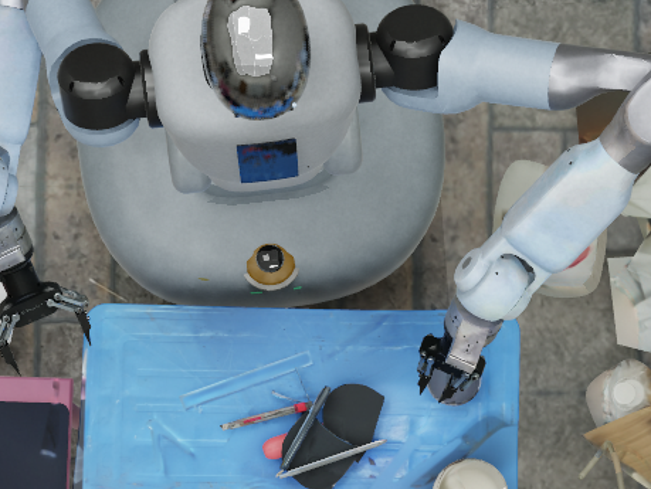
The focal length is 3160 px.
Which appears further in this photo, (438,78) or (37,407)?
(37,407)

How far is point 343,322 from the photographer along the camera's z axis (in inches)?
180.58

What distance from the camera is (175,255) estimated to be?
4.810 metres

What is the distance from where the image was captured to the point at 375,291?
16.631 feet

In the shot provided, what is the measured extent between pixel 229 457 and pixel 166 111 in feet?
2.243

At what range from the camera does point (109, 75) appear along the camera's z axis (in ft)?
13.363

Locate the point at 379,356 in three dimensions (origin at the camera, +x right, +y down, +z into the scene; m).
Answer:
(0.078, 0.162, 4.579)

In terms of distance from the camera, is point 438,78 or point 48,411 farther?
point 48,411

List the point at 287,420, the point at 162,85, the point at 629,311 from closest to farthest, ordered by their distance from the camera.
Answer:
the point at 162,85 → the point at 287,420 → the point at 629,311

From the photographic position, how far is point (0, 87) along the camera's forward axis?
4288mm

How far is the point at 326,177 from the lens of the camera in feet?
15.760

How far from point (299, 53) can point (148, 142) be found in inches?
41.05

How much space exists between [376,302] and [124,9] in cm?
63.0

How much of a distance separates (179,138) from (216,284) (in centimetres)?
74.8

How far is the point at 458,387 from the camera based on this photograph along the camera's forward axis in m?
4.569

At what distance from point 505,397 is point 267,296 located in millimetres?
470

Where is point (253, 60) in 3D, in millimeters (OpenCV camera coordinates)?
(-87, -221, 3792)

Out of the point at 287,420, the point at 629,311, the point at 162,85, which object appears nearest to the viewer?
the point at 162,85

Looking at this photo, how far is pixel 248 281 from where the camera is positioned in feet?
15.771

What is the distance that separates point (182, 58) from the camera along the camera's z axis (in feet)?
13.313

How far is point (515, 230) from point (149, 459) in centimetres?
74.7

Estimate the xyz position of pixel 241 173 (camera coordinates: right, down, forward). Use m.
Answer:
(-0.111, -0.094, 4.179)

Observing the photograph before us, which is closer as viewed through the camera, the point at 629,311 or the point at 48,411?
the point at 48,411
